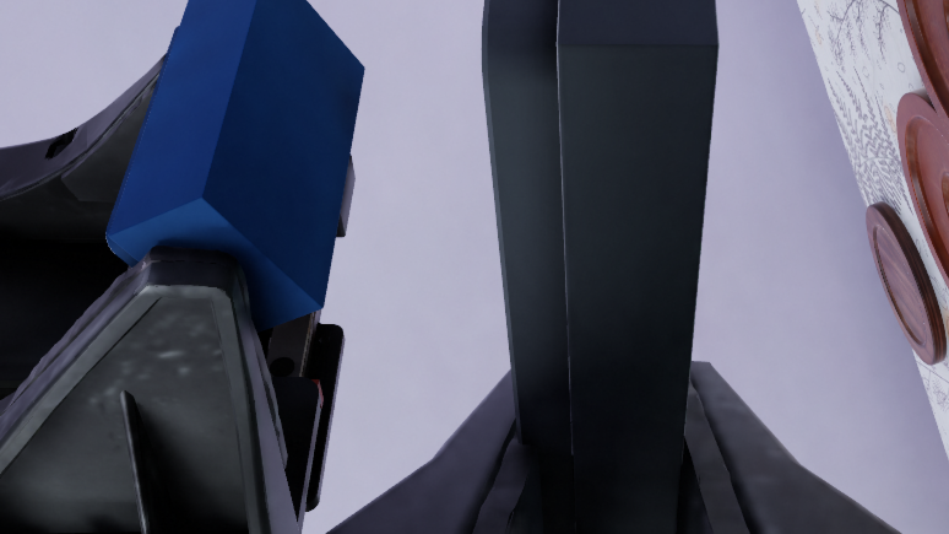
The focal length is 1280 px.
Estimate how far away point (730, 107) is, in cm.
78.2
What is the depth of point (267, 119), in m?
0.225
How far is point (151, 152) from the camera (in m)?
0.217
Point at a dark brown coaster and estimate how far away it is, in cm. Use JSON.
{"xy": [910, 290], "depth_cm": 66.1}
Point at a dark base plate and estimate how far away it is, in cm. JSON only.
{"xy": [575, 38], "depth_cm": 7.3}
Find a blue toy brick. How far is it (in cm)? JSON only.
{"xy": [242, 190], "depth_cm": 21.1}
